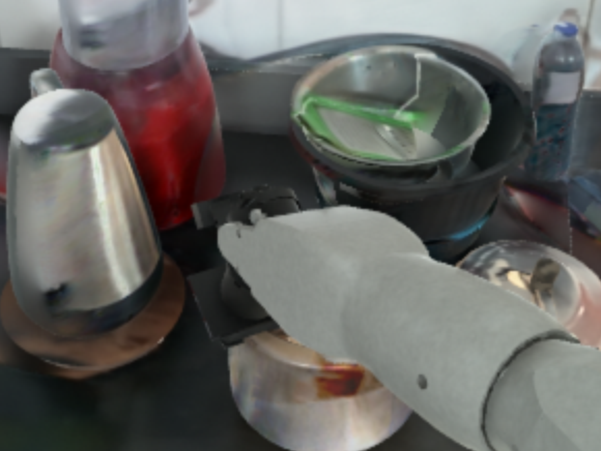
the steel kettle at pixel [56, 195] depth value	4.1 feet
d(point [96, 149], the steel kettle at pixel [56, 195])	0.2 feet
point [164, 282] camera depth	4.7 feet
point [510, 327] camera distance	2.6 feet
the round wooden board at pixel [90, 352] depth (from camera)	4.4 feet
